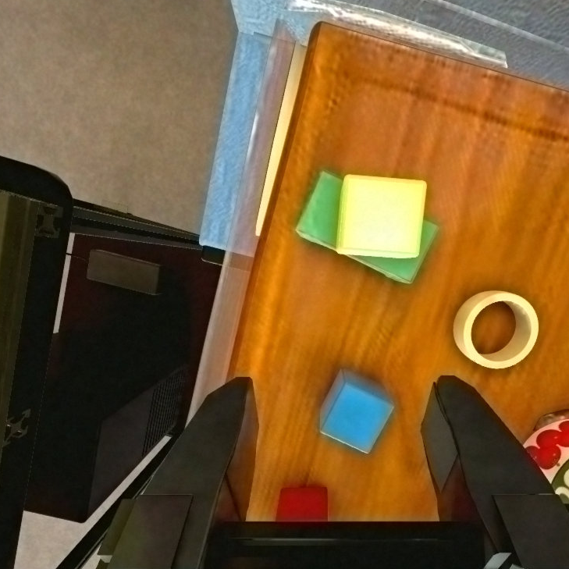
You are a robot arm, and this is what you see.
Operator: Tell me how much farther the gripper must advance to line up with the blue cube at (359, 411).
Robot: 0.041 metres
Operator: Forward gap along the approach axis between gripper tips and the yellow cube at (373, 210)?
Robot: 0.058 metres
Operator: The gripper needs to line up with the white ring at (513, 353); what side-to-side move does that take?
Robot: right 0.100 metres
Operator: Is the blue cube at (359, 411) left or right of the gripper, and by how much?
Robot: right 0.014 metres
Operator: Should the end effector go left or right so it's aligned with the yellow cube at (373, 210)?
Robot: right
Operator: lateral offset of the spot at (315, 88) from the gripper fingers?
Robot: left 0.009 metres
